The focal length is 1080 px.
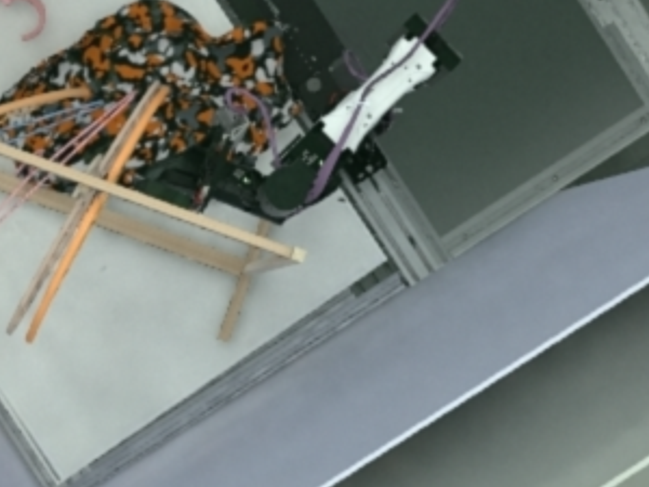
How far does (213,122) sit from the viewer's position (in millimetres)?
1519

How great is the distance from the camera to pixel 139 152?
189.2 cm

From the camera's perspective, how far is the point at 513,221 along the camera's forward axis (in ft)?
6.51

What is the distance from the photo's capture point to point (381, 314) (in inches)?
72.32

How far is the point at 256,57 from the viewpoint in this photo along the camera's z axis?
6.356ft

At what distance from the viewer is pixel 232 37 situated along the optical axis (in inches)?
74.77

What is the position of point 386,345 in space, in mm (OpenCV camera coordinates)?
(82, 141, 1528)

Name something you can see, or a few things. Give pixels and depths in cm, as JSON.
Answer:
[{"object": "beige hanger", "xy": [33, 286], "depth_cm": 141.3}, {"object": "wooden clothes rack", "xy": [252, 269], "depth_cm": 175.5}]

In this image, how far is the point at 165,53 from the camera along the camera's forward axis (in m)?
1.91

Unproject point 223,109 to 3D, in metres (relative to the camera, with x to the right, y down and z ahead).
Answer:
(-0.140, -0.184, 1.499)

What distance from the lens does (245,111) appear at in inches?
58.42
